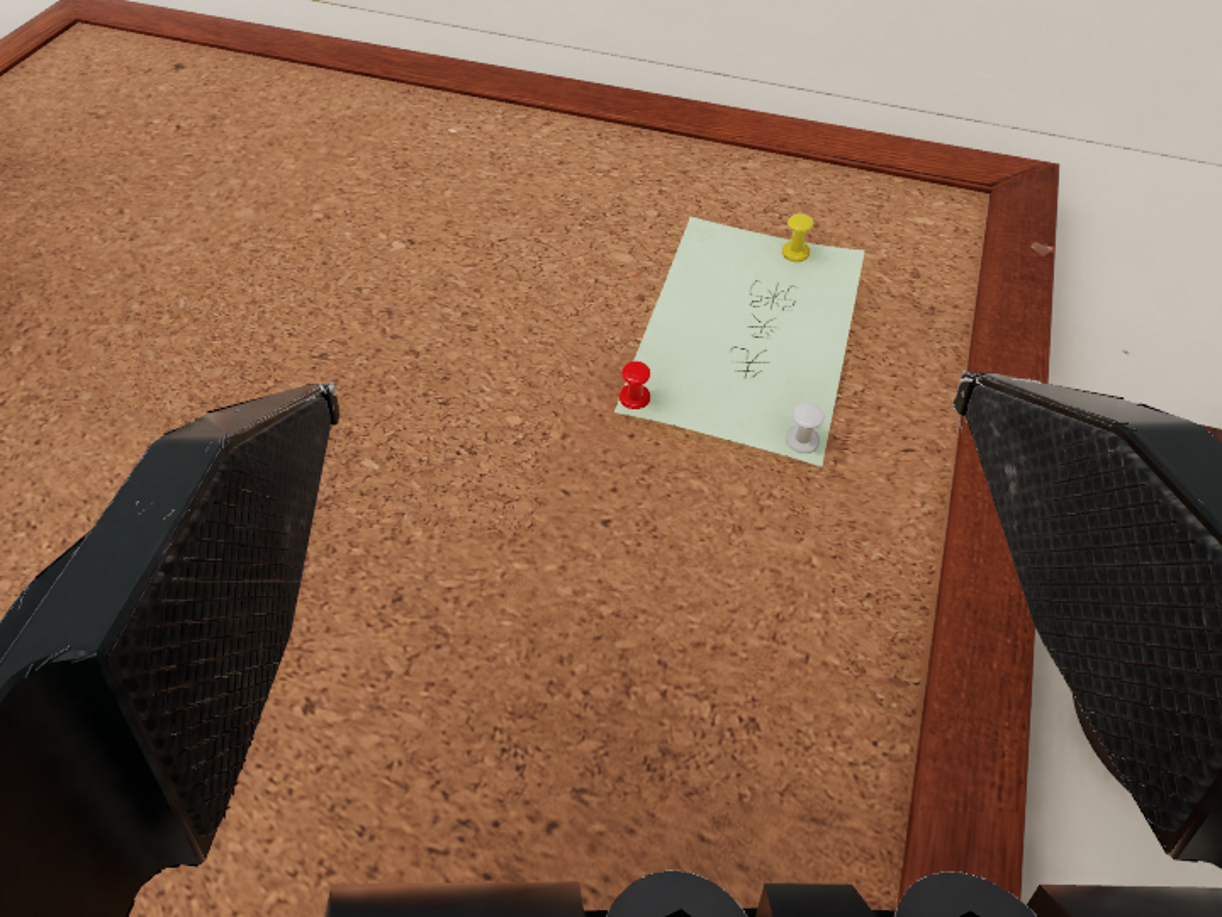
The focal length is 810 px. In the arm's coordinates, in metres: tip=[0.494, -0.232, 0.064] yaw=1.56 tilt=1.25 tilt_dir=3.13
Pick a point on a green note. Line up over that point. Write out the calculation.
Green note: at (742, 337)
Where the gripper would land: (631, 627)
Offset right in the image ≈ 0.033 m
Offset up in the image ≈ 0.078 m
Image right, in the arm's axes = (cos(yaw), sin(yaw)) = (cos(1.56), sin(1.56)) = (0.011, 1.000)
Image up, in the arm's axes = (-sin(yaw), cos(yaw)) = (-1.000, 0.011)
Move = offset right × image right + offset up × image up = 0.033 × (0.011, 1.000) + 0.078 × (-1.000, 0.011) = (-0.078, 0.034) m
Goal = tip + move = (0.494, -0.232) + (-0.078, 0.034) = (0.416, -0.198) m
Distance to move = √((-0.078)² + 0.034²) = 0.085 m
Already lined up (within 0.02 m)? 0.085 ≥ 0.02, so no
